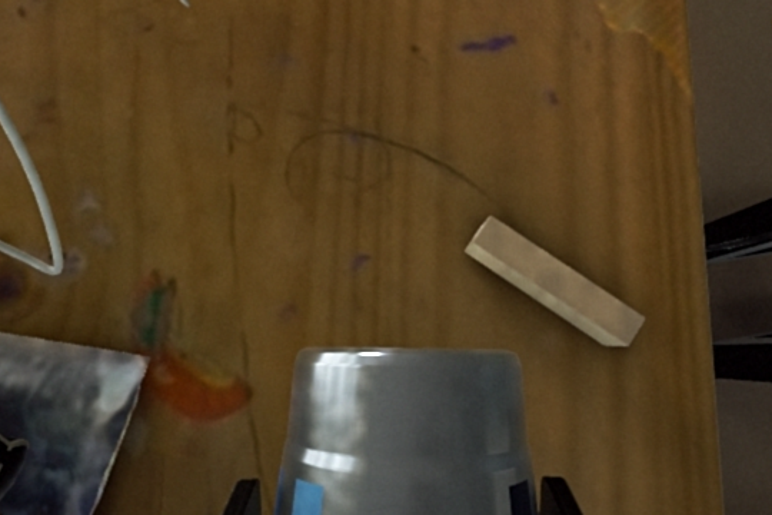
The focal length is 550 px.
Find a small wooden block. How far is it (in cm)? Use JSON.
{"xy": [538, 271], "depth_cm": 22.6}
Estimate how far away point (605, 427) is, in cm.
24.2
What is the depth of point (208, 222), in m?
0.254
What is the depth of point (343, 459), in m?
0.125
